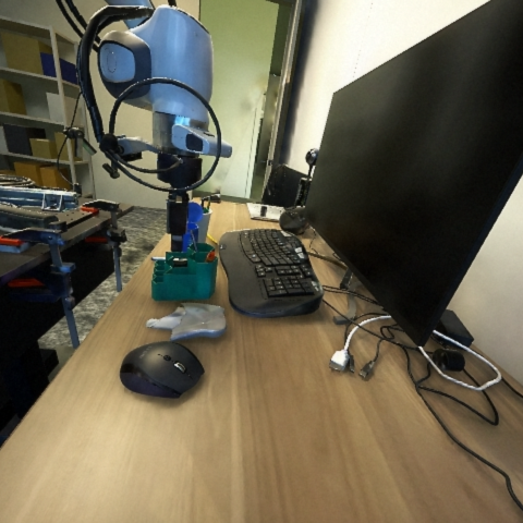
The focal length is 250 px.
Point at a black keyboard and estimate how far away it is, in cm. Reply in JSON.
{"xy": [286, 268], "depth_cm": 60.3}
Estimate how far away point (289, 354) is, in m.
0.412
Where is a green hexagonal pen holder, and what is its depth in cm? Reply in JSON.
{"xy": [192, 286], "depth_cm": 49.3}
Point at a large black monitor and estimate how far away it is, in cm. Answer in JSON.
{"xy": [474, 78], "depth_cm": 30.4}
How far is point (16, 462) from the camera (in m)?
0.230
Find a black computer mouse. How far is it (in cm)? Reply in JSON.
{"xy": [172, 365], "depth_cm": 31.4}
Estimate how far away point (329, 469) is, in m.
0.268
